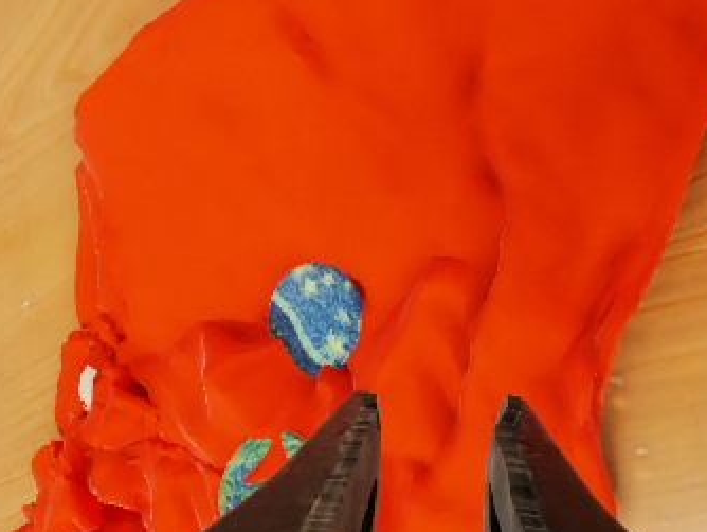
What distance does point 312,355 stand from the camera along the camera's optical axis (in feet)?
0.701

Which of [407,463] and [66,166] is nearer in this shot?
[407,463]

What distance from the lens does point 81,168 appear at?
0.274 m

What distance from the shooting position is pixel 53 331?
0.316 m

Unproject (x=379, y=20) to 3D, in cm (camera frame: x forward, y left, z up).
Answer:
(17.3, -0.9, 7.7)

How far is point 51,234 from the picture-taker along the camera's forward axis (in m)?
0.311

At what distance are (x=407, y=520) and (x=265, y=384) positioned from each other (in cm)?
7.3

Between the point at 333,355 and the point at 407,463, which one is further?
the point at 333,355

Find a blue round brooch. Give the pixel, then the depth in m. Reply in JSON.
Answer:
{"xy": [316, 316], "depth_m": 0.213}

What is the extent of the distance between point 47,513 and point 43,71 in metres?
0.212

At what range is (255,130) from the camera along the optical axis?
0.675 feet

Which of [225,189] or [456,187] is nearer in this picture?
[456,187]

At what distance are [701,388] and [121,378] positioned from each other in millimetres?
230

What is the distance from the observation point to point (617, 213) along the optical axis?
14.7cm

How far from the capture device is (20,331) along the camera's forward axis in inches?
13.07

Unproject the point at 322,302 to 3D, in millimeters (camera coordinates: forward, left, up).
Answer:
(212, 10, -13)

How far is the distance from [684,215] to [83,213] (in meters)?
0.256

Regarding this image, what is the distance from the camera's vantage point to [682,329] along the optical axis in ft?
0.511
